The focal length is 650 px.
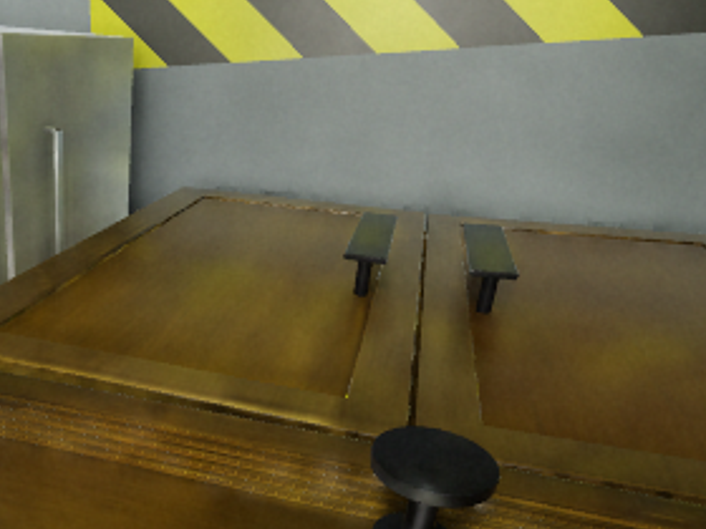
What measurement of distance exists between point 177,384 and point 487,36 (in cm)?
64.2

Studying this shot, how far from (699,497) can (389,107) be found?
2.113 feet

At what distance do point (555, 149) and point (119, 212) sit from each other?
0.55 meters

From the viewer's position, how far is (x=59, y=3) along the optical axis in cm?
88.1

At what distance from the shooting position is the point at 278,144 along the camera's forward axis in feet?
2.98

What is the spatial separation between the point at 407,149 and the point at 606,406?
0.54 metres

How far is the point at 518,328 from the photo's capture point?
0.52m

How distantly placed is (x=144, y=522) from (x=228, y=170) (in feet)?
2.40

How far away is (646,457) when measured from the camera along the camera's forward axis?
354 millimetres

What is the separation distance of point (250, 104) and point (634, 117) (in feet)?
1.45

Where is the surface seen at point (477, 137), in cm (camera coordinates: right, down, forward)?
(13.2, -14.4, 89.0)

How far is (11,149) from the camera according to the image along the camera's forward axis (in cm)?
59.3

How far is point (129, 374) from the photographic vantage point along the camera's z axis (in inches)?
13.95

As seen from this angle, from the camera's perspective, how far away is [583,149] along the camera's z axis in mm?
885

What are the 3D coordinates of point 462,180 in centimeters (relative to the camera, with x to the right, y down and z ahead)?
(11.9, -9.6, 90.4)

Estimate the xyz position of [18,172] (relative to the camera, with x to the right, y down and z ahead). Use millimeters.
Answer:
(-335, -94, 611)

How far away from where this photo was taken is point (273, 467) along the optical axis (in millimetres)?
288

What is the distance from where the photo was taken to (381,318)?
495 millimetres
